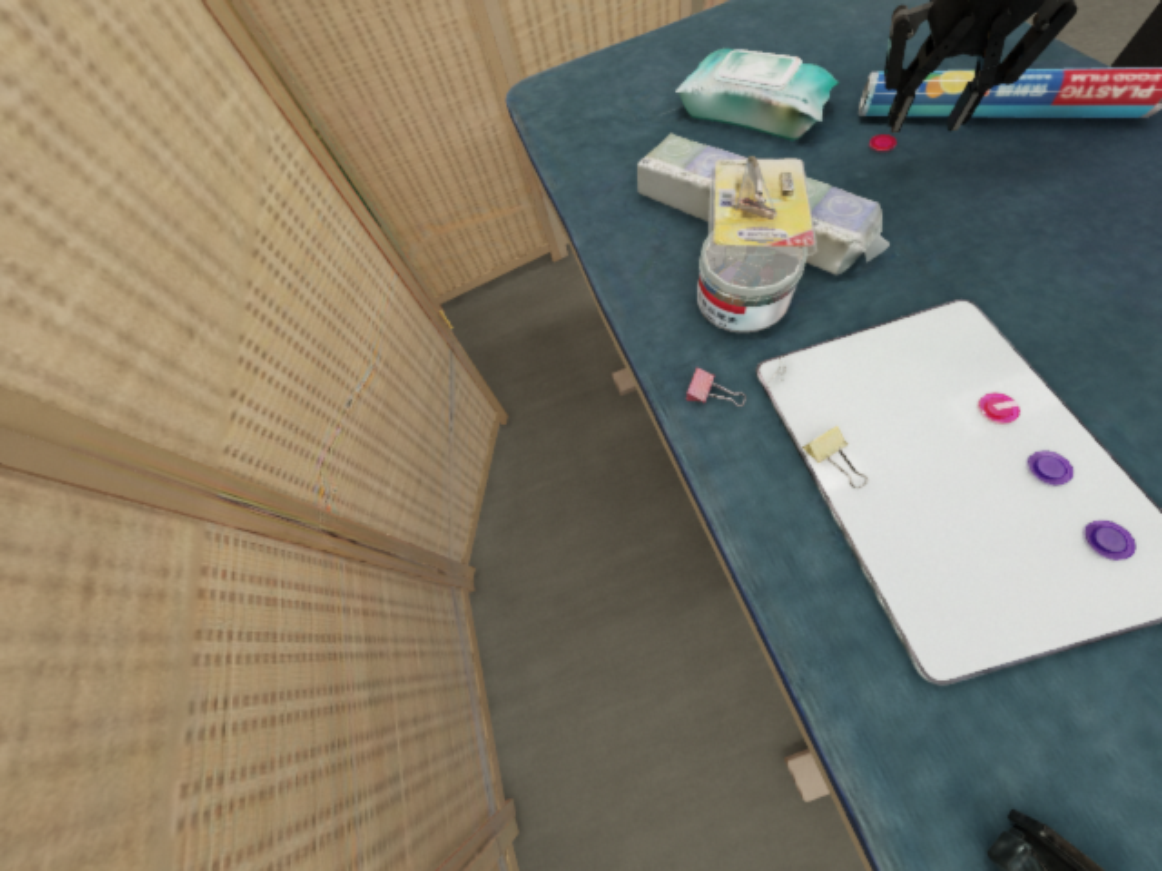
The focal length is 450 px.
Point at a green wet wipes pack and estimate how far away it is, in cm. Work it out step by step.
Location: (772, 78)
Edges: (691, 74), (822, 105)
Apparent size = √((822 − 691)² + (105 − 74)²) = 135 px
True size ≈ 18.4 cm
Depth = focal length × true size / apparent size = 450 × 18.4 / 135 = 61.3 cm
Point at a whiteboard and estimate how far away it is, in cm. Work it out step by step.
Location: (910, 381)
Edges: (851, 551), (1085, 424)
Apparent size = √((1085 − 851)² + (551 − 424)²) = 266 px
True size ≈ 23.1 cm
Depth = focal length × true size / apparent size = 450 × 23.1 / 266 = 39.1 cm
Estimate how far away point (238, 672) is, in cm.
45.6
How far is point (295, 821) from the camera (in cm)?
46.0
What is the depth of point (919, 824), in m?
0.296
